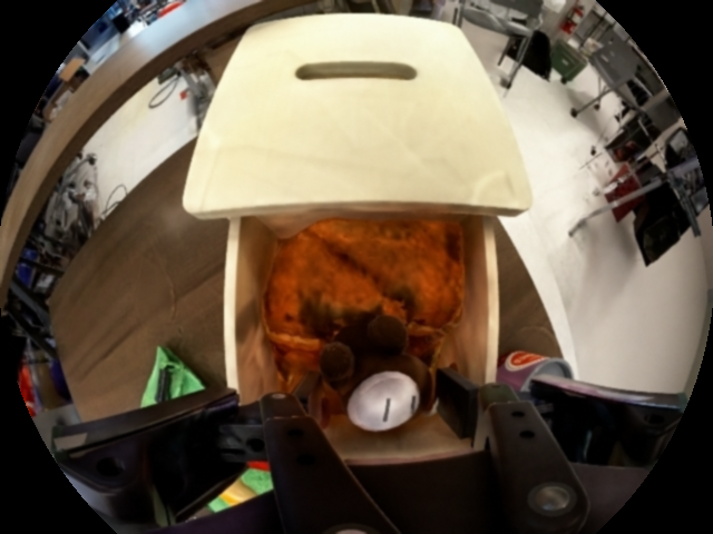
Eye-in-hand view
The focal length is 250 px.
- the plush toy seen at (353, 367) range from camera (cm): 9.9
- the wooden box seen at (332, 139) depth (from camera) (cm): 8.5
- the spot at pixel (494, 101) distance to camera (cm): 9.1
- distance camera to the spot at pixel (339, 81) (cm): 9.0
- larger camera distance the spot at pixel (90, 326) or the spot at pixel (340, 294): spot at pixel (90, 326)
